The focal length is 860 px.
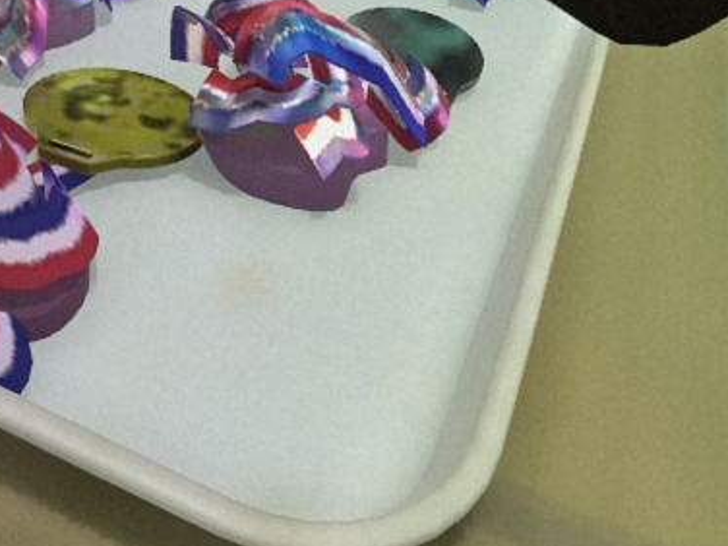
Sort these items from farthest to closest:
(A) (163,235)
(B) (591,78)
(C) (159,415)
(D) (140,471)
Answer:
1. (B) (591,78)
2. (A) (163,235)
3. (C) (159,415)
4. (D) (140,471)

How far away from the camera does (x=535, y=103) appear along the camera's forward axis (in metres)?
0.23

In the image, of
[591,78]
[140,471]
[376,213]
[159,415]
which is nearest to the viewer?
[140,471]

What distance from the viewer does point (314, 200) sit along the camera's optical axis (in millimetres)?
175

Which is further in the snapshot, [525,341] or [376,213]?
[376,213]

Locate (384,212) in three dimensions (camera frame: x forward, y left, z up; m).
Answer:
(0.182, -0.004, 0.013)

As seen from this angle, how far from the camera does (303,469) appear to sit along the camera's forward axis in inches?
5.08

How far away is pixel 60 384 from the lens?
0.13m

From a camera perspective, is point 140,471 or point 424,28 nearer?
point 140,471

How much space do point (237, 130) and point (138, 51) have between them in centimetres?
5.4

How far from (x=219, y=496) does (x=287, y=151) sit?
0.269 feet

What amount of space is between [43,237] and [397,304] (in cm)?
6.5

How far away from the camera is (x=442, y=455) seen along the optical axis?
13.1 cm

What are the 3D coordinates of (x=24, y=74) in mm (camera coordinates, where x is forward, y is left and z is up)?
(186, 76, 45)

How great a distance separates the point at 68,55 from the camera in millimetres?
201

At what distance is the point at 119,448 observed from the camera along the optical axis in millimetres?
111

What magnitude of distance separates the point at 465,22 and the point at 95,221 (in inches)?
5.78

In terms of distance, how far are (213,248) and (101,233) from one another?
2.1cm

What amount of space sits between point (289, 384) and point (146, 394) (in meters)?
0.02

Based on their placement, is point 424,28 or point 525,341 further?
point 424,28

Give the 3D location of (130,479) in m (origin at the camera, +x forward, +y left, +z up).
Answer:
(0.109, 0.030, -0.027)

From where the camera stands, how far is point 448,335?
0.16m

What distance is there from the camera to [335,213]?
0.582ft
